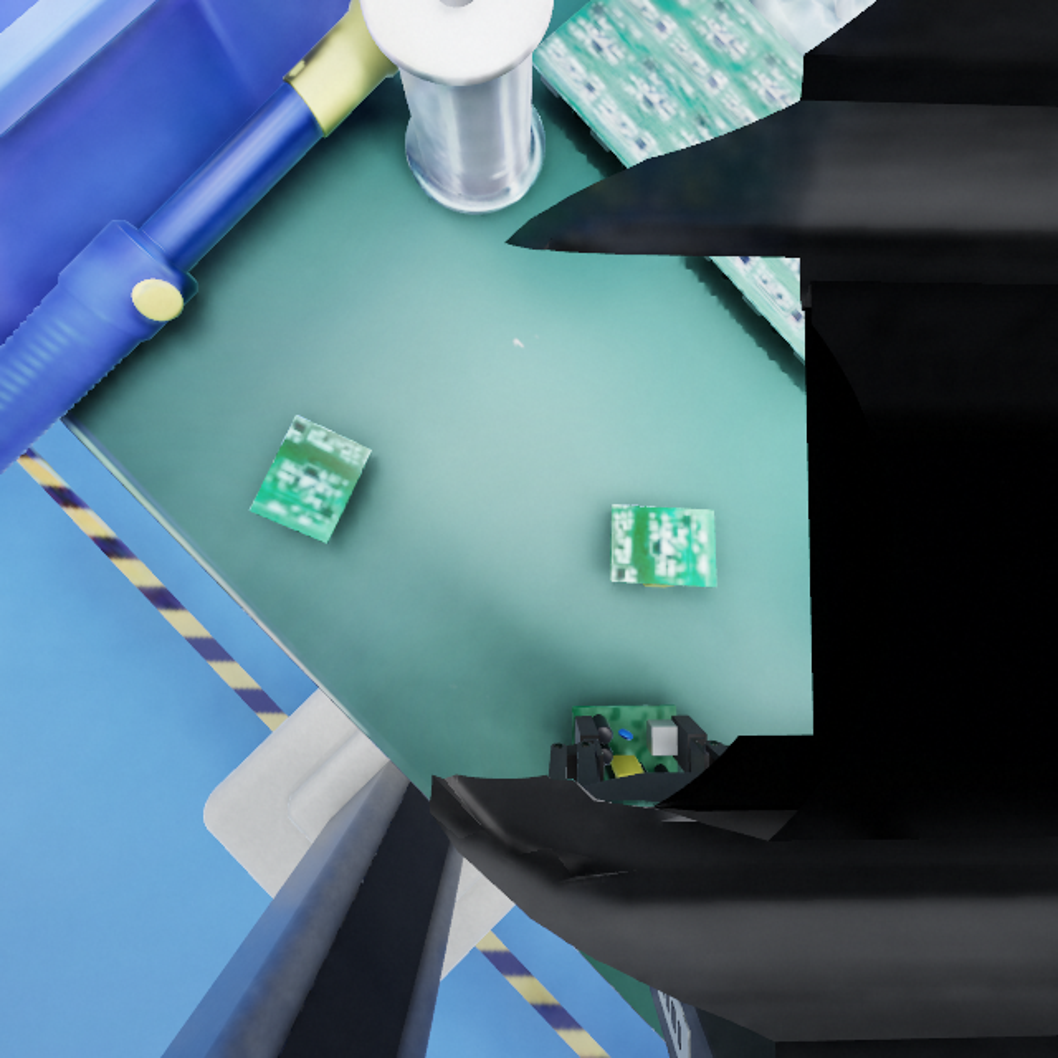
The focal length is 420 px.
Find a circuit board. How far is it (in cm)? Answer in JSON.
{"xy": [318, 462], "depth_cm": 19.2}
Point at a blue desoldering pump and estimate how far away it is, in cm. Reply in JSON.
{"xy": [106, 288], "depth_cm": 17.8}
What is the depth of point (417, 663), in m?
0.206
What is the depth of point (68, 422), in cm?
20.8
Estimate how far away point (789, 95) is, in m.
0.200
